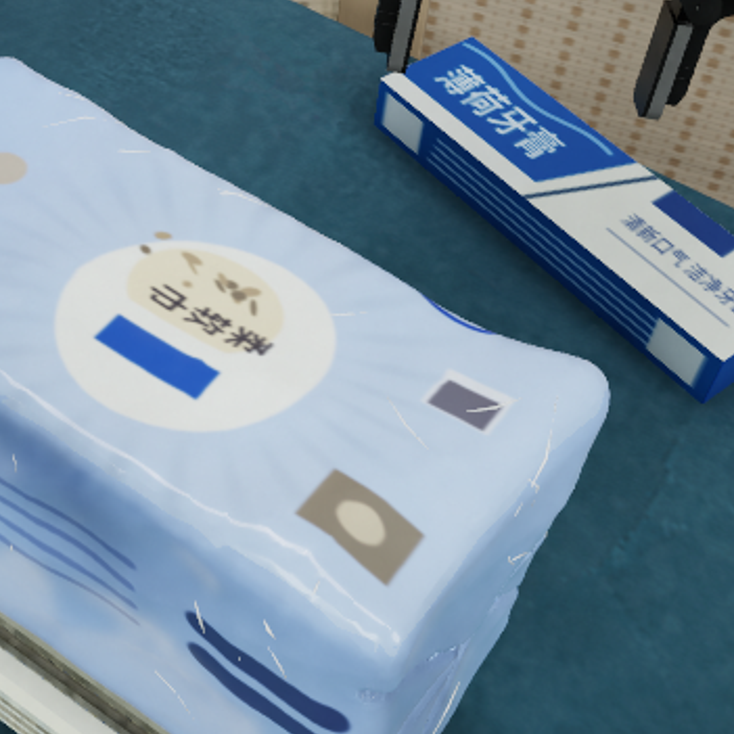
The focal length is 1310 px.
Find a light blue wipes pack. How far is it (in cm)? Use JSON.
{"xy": [155, 410], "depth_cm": 29.9}
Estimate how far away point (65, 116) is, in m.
0.358
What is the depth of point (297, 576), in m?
0.271
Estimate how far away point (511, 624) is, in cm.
50.0
